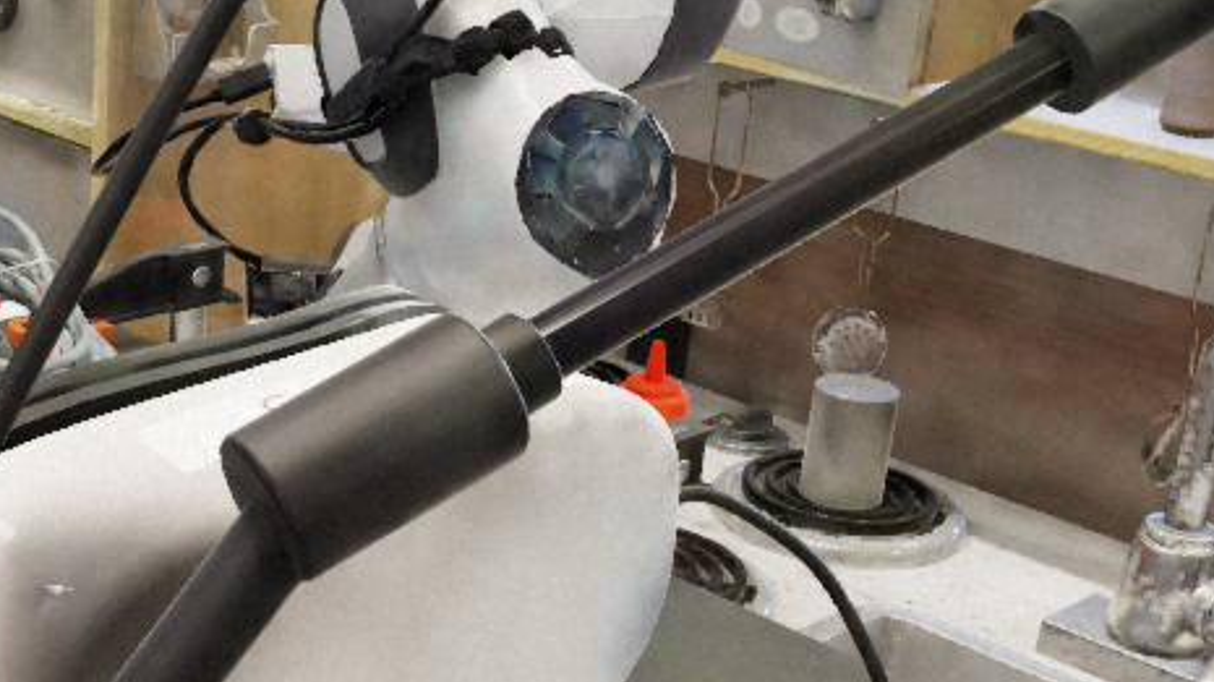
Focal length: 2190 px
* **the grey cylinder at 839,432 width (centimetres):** 4.3
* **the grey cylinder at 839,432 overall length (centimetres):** 7.3
